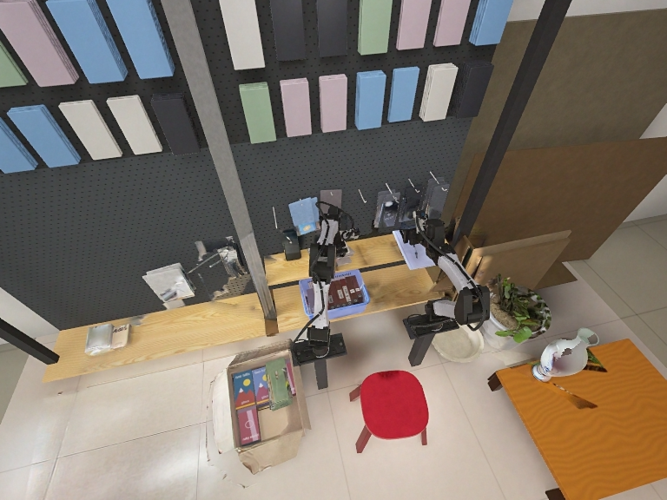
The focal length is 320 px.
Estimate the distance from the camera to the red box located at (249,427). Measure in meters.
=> 1.47 metres
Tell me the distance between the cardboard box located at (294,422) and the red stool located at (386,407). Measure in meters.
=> 0.48 metres
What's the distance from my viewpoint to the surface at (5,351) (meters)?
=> 1.77 metres
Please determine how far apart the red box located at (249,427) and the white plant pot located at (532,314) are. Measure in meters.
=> 1.50 metres
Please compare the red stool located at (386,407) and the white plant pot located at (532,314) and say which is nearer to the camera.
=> The red stool
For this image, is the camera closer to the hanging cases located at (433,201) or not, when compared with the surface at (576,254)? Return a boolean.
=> True
